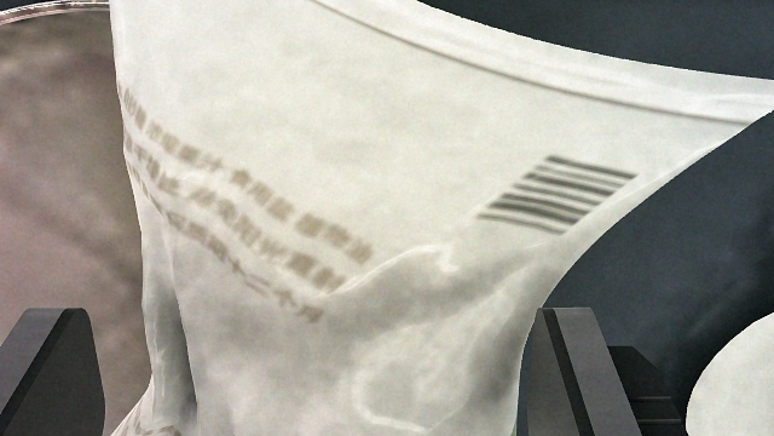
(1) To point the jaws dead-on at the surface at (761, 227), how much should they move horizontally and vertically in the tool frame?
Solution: right 9.0 centimeters, down 1.4 centimeters
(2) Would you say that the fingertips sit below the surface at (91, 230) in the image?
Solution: yes
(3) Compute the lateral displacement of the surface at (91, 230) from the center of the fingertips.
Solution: left 5.3 centimeters
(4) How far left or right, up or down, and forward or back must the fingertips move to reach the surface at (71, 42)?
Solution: left 4.9 centimeters, up 2.8 centimeters, forward 6.3 centimeters
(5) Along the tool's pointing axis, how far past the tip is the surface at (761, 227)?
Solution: roughly 6.8 centimeters
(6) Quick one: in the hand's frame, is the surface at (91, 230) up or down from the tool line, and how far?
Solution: down 1.4 centimeters
